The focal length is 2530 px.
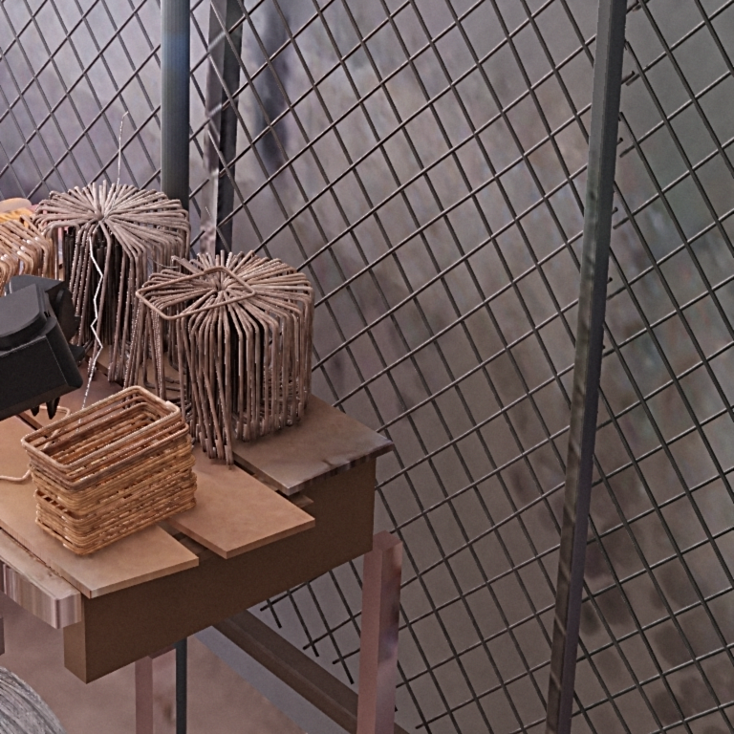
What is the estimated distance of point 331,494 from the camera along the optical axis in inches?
139.96

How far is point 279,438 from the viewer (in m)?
3.567

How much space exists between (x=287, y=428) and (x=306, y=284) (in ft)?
0.679

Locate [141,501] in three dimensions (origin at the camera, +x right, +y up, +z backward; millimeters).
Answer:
(-297, -177, -3330)

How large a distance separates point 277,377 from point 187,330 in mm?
156

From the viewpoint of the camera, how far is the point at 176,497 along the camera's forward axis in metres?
3.369

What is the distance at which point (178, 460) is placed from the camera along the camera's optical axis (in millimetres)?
3352

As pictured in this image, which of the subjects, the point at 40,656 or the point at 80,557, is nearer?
the point at 80,557

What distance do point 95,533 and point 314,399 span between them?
0.496m

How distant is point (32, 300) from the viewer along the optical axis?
10.293 feet

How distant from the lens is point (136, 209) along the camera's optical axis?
3.751m

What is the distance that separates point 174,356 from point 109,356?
0.329 ft

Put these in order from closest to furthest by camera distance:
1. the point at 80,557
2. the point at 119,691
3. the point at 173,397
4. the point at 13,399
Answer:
the point at 13,399 < the point at 80,557 < the point at 173,397 < the point at 119,691

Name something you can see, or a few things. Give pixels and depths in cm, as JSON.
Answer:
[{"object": "blue-green pole", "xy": [171, 20], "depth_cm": 376.7}]

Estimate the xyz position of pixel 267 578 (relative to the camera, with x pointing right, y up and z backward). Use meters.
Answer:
(-0.140, -0.296, -3.535)

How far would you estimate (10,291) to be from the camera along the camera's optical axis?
3.312 meters

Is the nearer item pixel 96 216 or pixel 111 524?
pixel 111 524

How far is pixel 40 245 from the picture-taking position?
3681 millimetres
